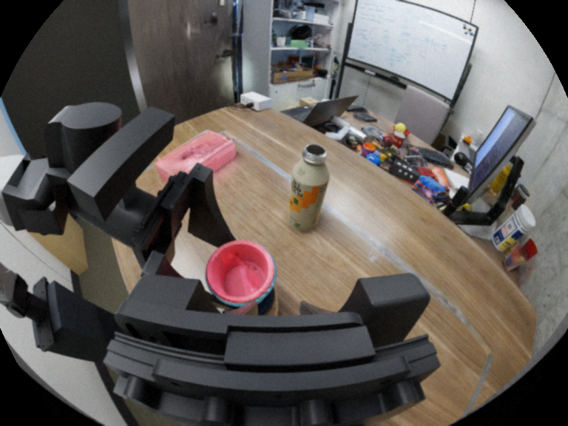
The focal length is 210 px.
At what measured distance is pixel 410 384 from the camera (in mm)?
29

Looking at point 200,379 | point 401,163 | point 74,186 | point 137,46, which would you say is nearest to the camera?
point 200,379

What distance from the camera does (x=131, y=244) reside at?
0.429 feet

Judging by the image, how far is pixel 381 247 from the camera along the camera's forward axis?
1.390ft

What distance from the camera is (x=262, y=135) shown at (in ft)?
2.230

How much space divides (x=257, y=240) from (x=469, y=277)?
21.06 inches

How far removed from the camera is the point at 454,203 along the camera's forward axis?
1.646 ft

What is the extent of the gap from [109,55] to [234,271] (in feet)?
6.157

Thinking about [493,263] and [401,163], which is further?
[401,163]

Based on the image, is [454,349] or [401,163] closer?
[454,349]

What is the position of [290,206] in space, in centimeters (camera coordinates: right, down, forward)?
(1.2, -1.2, 41.1)

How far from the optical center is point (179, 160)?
49.3 centimetres

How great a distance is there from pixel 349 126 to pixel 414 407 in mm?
1053

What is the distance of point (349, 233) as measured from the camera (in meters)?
0.444

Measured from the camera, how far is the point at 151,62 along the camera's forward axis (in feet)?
3.894

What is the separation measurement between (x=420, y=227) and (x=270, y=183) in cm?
40.7

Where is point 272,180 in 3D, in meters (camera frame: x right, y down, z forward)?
(-0.029, -0.085, 0.538)

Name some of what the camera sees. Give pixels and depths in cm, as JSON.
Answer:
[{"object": "dark keyboard", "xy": [434, 155], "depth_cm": 91.5}, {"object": "pink stacking cup", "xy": [242, 263], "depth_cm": 25.3}, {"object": "bottle", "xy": [312, 161], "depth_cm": 31.8}]
